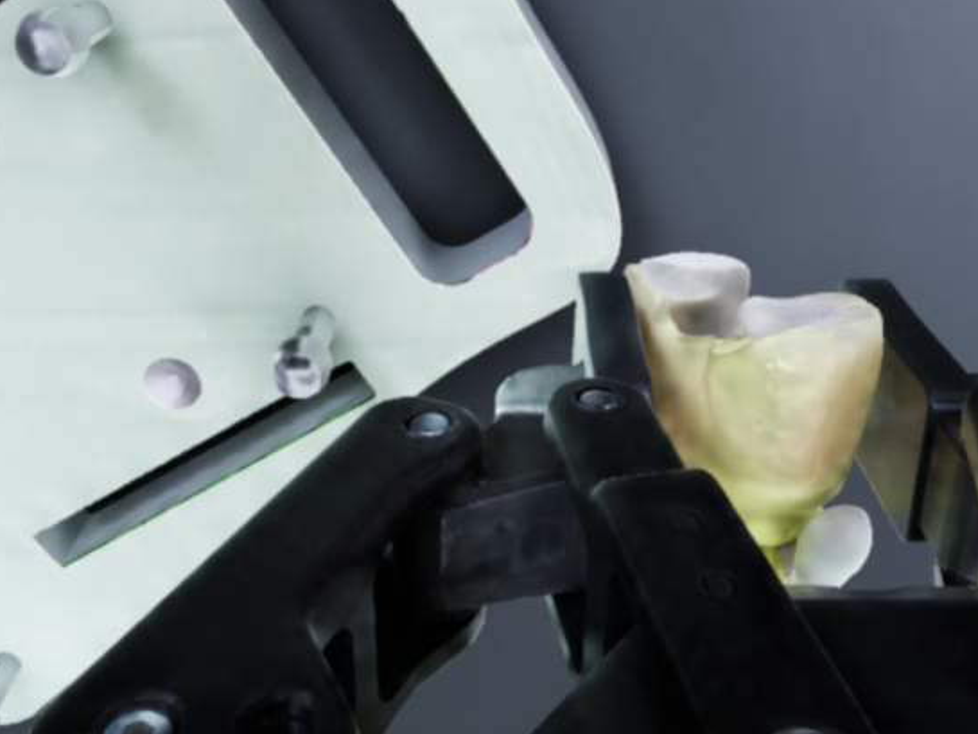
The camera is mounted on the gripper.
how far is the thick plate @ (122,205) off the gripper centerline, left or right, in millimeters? 115 millimeters left, approximately.
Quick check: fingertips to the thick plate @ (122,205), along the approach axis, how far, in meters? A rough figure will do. 0.07 meters or so.
